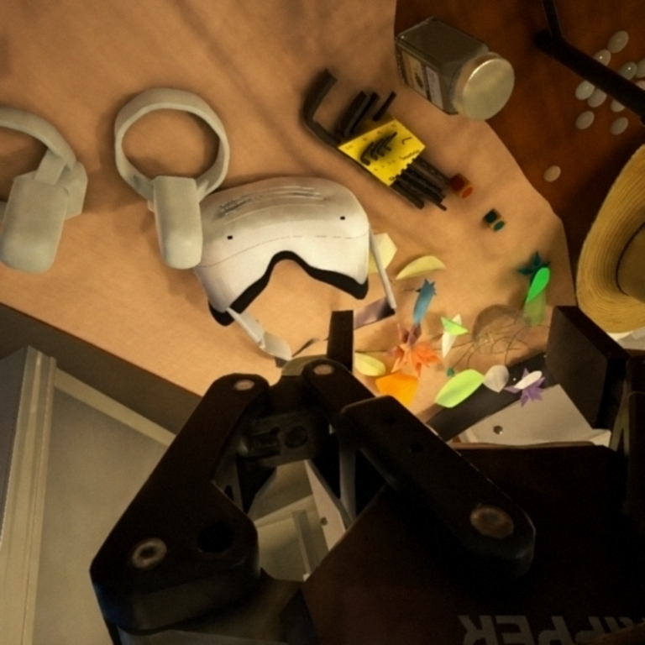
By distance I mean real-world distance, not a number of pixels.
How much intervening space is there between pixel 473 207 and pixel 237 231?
0.293 meters

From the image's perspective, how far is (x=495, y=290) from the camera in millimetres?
707

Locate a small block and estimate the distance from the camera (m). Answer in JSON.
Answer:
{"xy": [462, 191], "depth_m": 0.521}

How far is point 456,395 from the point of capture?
0.664 metres

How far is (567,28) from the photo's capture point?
0.453m

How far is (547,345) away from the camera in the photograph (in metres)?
0.162

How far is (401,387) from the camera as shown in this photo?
2.516ft

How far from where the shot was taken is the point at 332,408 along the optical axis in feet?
0.345

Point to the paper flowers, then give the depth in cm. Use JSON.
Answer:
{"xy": [415, 353], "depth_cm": 67.5}

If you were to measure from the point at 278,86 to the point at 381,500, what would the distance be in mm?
396

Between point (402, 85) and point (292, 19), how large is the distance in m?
0.114

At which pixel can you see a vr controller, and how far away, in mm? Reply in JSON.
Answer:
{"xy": [180, 252], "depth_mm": 359}

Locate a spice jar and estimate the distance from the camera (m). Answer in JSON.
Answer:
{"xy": [468, 83], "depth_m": 0.346}

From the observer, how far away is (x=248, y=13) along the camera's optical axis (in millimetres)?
370

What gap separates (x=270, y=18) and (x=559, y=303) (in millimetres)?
603

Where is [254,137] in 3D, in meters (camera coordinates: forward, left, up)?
(0.445, 0.061, 0.164)

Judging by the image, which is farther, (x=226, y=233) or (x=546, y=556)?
(x=226, y=233)

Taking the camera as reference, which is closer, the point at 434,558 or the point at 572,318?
the point at 434,558

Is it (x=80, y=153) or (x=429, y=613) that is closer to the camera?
(x=429, y=613)

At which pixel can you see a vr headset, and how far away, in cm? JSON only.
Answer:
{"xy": [327, 233], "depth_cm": 42.9}

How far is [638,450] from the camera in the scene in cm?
8.3

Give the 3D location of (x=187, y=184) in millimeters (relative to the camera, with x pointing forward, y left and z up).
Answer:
(396, 106, 109)

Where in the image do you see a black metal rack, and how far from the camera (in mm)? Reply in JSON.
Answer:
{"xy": [625, 90], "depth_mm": 371}
